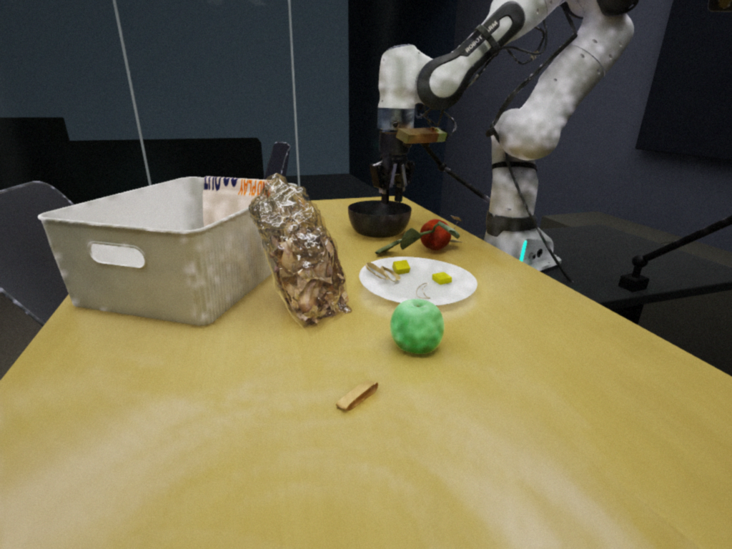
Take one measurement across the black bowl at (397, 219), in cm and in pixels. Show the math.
True size ≈ 15.6 cm
Edge pixels: (349, 219), (409, 219)
Size in the image = 409 − 349 = 60 px
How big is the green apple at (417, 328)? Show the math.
True size ≈ 7.8 cm
Edge pixels: (417, 298), (417, 353)
Size in the image = 353 − 298 = 55 px
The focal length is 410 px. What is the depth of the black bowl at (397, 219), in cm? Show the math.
Distance = focal length × true size / size in the image = 410 × 15.6 / 60 = 106.6 cm
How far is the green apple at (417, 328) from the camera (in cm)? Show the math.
Distance = focal length × true size / size in the image = 410 × 7.8 / 55 = 58.1 cm
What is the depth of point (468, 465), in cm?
40.6
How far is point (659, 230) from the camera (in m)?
2.217
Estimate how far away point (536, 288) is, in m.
0.798
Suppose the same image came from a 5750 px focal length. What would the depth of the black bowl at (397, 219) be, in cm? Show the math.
Distance = focal length × true size / size in the image = 5750 × 15.6 / 60 = 1495.0 cm
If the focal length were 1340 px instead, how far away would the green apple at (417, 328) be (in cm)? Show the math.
Distance = focal length × true size / size in the image = 1340 × 7.8 / 55 = 190.0 cm
